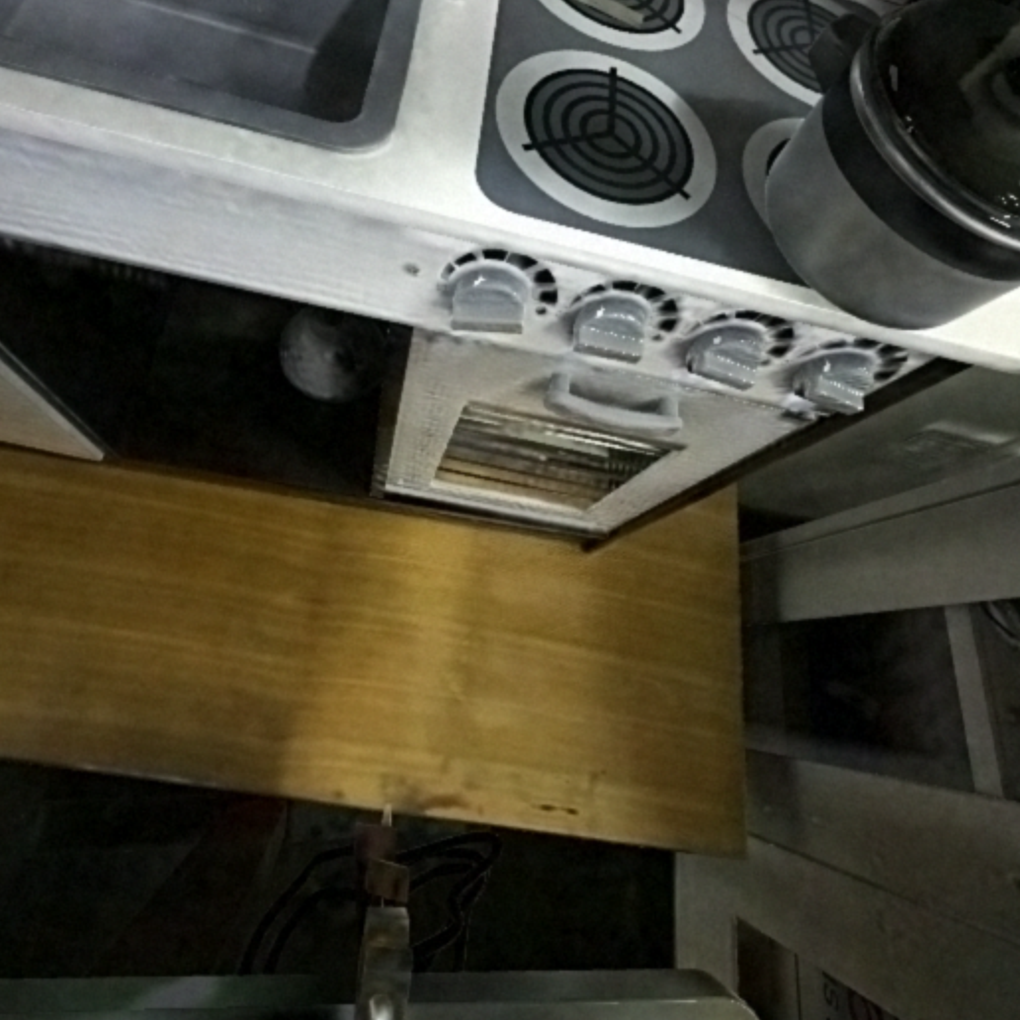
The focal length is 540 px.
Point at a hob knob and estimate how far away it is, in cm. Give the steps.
Position in the image: (615, 335)
Opposite edges: (573, 327), (643, 333)
Size in the image = √((643 - 573)² + (333 - 327)²) = 70 px
Actual size ≈ 3.8 cm
Depth = focal length × actual size / size in the image = 540 × 3.8 / 70 = 29.3 cm
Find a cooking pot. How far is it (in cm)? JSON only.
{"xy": [837, 200], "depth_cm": 22.5}
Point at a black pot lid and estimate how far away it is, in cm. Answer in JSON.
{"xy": [1015, 131], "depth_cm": 19.5}
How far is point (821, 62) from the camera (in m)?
0.234
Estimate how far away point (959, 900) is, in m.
0.538
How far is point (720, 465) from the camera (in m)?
0.462
